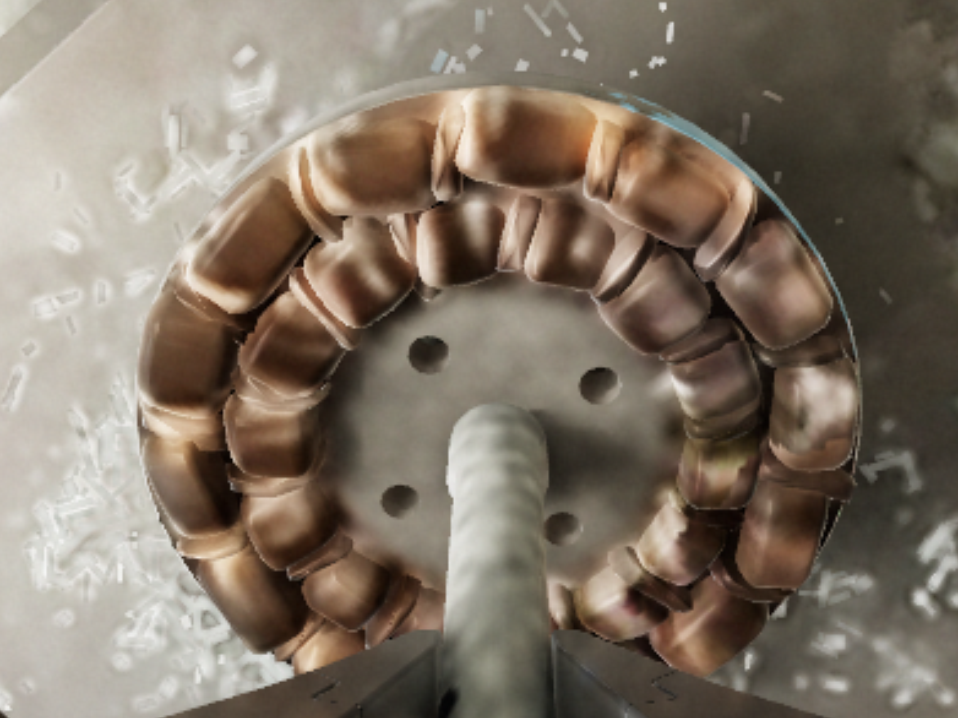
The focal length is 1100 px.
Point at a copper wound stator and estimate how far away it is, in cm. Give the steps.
Position in the image: (275, 430)
Opposite edges: (159, 521), (832, 278)
Apparent span = √((832 - 159)² + (521 - 278)²) = 716 px
Real span ≈ 13.2 cm
Distance = focal length × real span / apparent span = 1100 × 13.2 / 716 = 20.3 cm
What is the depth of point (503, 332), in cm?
20.1
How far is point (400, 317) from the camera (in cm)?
20.0
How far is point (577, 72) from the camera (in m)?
0.251
